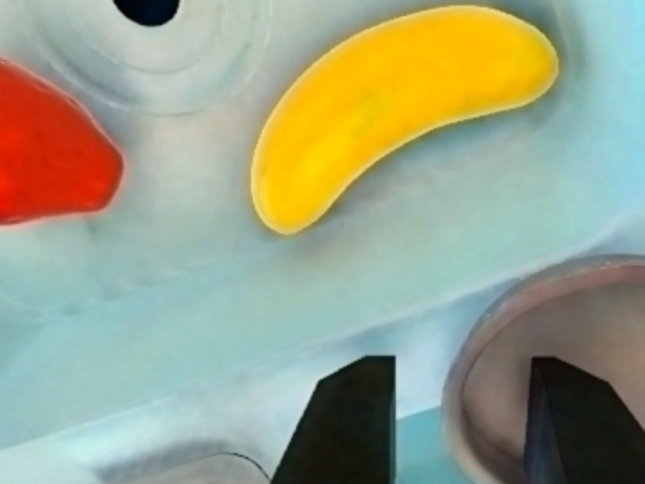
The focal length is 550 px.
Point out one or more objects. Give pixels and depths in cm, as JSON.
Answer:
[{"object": "red strawberry", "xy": [17, 139], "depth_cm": 13.4}, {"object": "yellow banana", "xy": [382, 80], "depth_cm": 11.7}]

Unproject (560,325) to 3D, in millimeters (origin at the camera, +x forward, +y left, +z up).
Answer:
(102, -47, -16)

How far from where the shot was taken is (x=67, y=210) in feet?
0.49

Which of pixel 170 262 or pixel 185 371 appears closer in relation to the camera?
pixel 185 371

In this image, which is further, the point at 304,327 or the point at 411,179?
the point at 411,179

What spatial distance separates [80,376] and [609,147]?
0.472ft

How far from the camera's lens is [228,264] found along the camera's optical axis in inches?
6.82

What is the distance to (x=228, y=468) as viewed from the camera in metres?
0.13

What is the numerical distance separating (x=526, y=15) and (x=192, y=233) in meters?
0.12

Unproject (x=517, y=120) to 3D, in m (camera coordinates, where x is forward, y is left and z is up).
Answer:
(0.144, -0.054, 0.034)

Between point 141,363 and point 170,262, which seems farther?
point 170,262

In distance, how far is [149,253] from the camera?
18.5cm

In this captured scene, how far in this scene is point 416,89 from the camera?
11.6 centimetres

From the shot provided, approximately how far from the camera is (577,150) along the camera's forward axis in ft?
0.39

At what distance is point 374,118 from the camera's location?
12.1 cm

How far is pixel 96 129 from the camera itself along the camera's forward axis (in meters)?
0.15

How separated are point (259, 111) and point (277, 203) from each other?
3.1 centimetres

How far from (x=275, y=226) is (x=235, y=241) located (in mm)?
31
